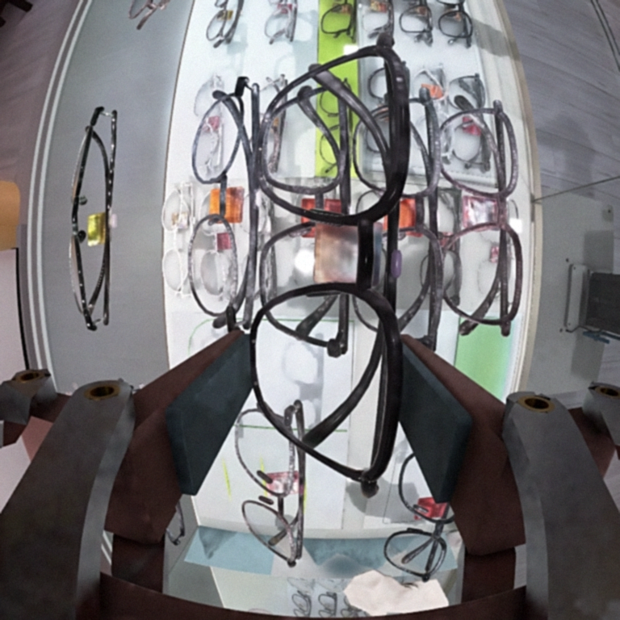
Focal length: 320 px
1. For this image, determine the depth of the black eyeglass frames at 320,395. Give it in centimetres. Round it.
9 centimetres.
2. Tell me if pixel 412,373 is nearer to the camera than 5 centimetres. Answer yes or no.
No.
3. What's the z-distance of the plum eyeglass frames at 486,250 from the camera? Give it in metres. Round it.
0.16 metres.
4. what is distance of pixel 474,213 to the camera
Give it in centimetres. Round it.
17 centimetres.
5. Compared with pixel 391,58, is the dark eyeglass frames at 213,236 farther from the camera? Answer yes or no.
Yes.
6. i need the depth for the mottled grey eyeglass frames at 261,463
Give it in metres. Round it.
0.18 metres.
